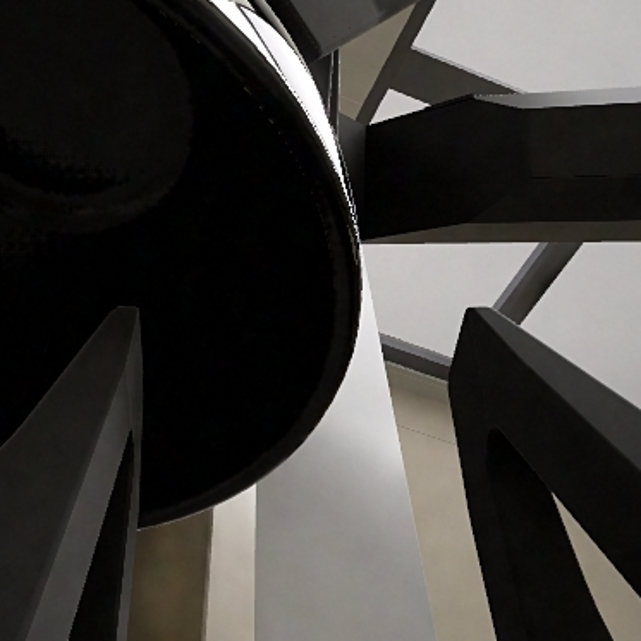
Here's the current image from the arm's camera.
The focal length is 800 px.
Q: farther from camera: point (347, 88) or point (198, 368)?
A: point (347, 88)
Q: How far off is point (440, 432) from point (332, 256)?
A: 198.5 centimetres
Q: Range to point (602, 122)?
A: 48.7 centimetres
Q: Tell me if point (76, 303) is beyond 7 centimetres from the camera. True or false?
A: true
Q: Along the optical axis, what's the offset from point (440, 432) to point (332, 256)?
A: -194.6 centimetres
